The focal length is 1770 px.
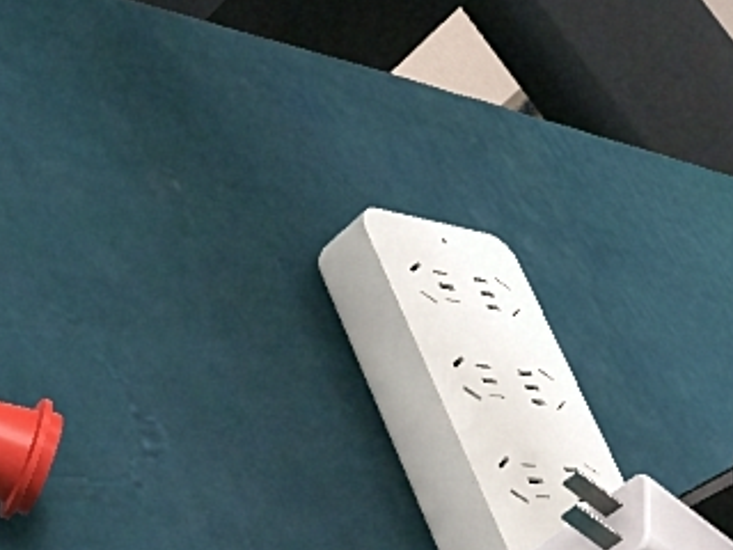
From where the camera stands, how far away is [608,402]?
29.96 inches

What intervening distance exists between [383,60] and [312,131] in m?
0.318

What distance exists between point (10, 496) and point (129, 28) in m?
0.259

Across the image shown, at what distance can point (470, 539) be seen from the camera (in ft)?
1.954

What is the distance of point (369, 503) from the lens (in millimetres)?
599

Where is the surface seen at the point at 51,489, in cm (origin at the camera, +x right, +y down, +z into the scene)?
(-8.9, 6.1, 49.9)

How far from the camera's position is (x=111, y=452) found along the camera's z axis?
52.6cm

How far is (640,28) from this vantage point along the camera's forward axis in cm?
167.5

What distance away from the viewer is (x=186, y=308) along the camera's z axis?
594mm

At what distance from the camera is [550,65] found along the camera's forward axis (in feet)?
4.972

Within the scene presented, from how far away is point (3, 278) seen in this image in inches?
21.24

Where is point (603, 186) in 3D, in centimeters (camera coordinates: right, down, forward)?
(12.0, -4.5, 89.5)

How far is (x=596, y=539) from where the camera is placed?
44.7cm

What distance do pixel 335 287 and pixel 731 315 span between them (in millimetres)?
327

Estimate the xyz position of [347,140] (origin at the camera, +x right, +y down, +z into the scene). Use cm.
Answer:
(-0.8, -5.6, 74.0)
